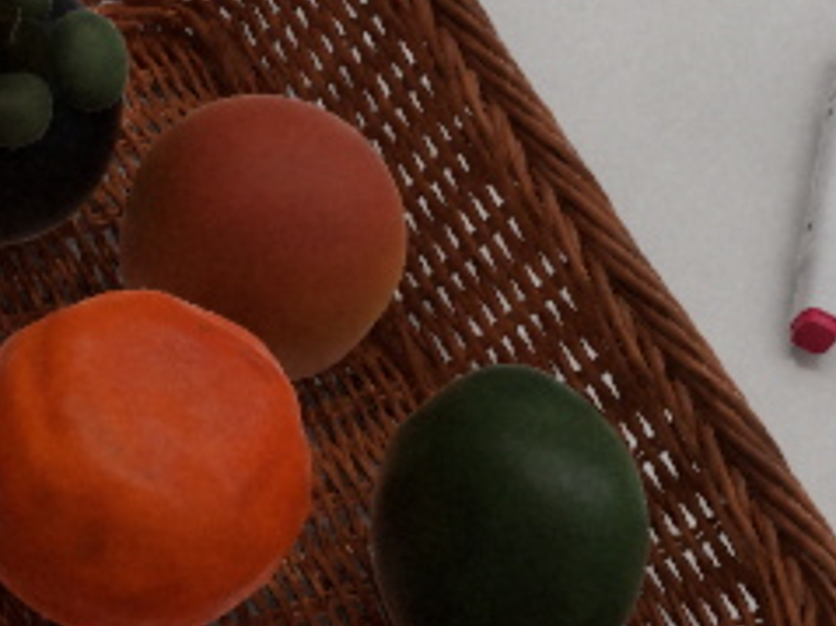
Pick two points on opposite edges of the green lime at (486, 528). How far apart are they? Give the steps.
Actual size ≈ 6.2 cm
Edge pixels: (368, 528), (649, 528)
Apparent size = 649 − 368 = 281 px
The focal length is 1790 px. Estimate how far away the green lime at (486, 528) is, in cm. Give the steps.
Depth = focal length × actual size / apparent size = 1790 × 6.2 / 281 = 39.5 cm
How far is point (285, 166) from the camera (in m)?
0.404
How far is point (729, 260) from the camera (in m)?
0.561
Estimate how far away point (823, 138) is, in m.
0.599
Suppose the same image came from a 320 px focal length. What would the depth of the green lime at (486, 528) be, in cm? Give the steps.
Depth = focal length × actual size / apparent size = 320 × 6.2 / 281 = 7.1 cm
